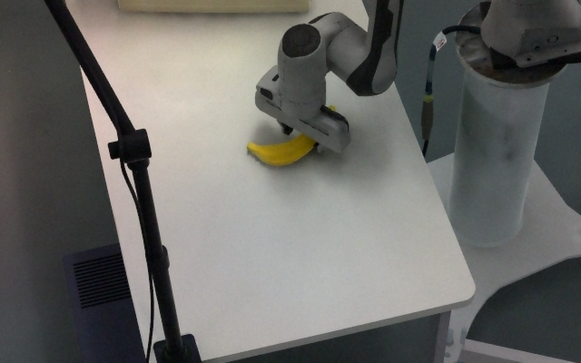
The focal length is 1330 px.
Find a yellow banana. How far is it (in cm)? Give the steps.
Position in the image: (278, 152)
Edges: (256, 155), (313, 145)
Span in the image = sqrt((313 - 256)**2 + (155 - 145)**2) = 58 px
Real span ~ 11.2 cm
Depth = focal length * real span / span in the image = 1330 * 11.2 / 58 = 256.8 cm
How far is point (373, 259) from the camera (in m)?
2.428
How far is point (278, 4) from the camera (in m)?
2.763
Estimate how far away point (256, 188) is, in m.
2.527
